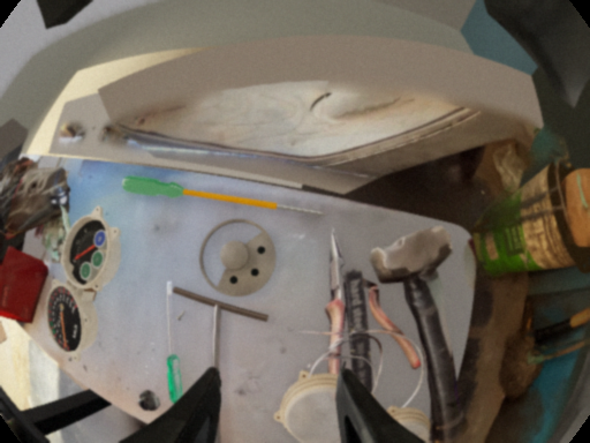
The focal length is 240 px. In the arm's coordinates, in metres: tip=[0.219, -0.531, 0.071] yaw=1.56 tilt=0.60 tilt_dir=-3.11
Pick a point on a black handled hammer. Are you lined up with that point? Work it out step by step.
Black handled hammer: at (422, 252)
Where the gripper would land, going straight down: (285, 326)
Offset right in the image: about 0.144 m
Offset up in the image: about 0.080 m
Image right, in the arm's axes = (cos(yaw), sin(yaw)) = (cos(1.56), sin(1.56)) = (0.011, 1.000)
Image up, in the arm's axes = (-sin(yaw), cos(yaw)) = (-1.000, 0.011)
Move = offset right * image right + offset up * image up = 0.144 * (0.011, 1.000) + 0.080 * (-1.000, 0.011) = (-0.078, 0.145) m
New position = tip + move = (0.219, -0.531) + (-0.078, 0.145) = (0.141, -0.386) m
Distance to move = sqrt((-0.078)^2 + 0.145^2) = 0.165 m
Lined up (within 0.02 m)? 0.165 >= 0.02, so no
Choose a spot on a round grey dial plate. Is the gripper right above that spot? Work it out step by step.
Round grey dial plate: at (236, 260)
Where the gripper would land, going straight down: (285, 326)
Offset right in the image: about -0.056 m
Offset up in the image: about 0.069 m
Image right, in the arm's axes = (cos(yaw), sin(yaw)) = (cos(1.56), sin(1.56)) = (0.011, 1.000)
Image up, in the arm's axes = (-sin(yaw), cos(yaw)) = (-1.000, 0.011)
Move = offset right * image right + offset up * image up = -0.056 * (0.011, 1.000) + 0.069 * (-1.000, 0.011) = (-0.070, -0.055) m
New position = tip + move = (0.219, -0.531) + (-0.070, -0.055) = (0.149, -0.586) m
Distance to move = sqrt((-0.070)^2 + (-0.055)^2) = 0.089 m
Lined up (within 0.02 m)? 0.089 >= 0.02, so no
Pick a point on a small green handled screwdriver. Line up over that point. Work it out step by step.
Small green handled screwdriver: at (173, 390)
Where the gripper would land, going straight down: (285, 326)
Offset right in the image: about -0.123 m
Offset up in the image: about -0.088 m
Image right, in the arm's axes = (cos(yaw), sin(yaw)) = (cos(1.56), sin(1.56)) = (0.011, 1.000)
Image up, in the arm's axes = (-sin(yaw), cos(yaw)) = (-1.000, 0.011)
Move = offset right * image right + offset up * image up = -0.123 * (0.011, 1.000) + (-0.088) * (-1.000, 0.011) = (0.087, -0.124) m
New position = tip + move = (0.219, -0.531) + (0.087, -0.124) = (0.306, -0.655) m
Distance to move = sqrt(0.087^2 + (-0.124)^2) = 0.151 m
Lined up before moving (within 0.02 m)? 0.151 >= 0.02, so no
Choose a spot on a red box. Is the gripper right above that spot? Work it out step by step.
Red box: at (32, 270)
Where the gripper would land, going straight down: (285, 326)
Offset right in the image: about -0.409 m
Offset up in the image: about 0.013 m
Image right, in the arm's axes = (cos(yaw), sin(yaw)) = (cos(1.56), sin(1.56)) = (0.011, 1.000)
Image up, in the arm's axes = (-sin(yaw), cos(yaw)) = (-1.000, 0.011)
Move = offset right * image right + offset up * image up = -0.409 * (0.011, 1.000) + 0.013 * (-1.000, 0.011) = (-0.017, -0.409) m
New position = tip + move = (0.219, -0.531) + (-0.017, -0.409) = (0.202, -0.940) m
Distance to move = sqrt((-0.017)^2 + (-0.409)^2) = 0.409 m
Lined up (within 0.02 m)? 0.409 >= 0.02, so no
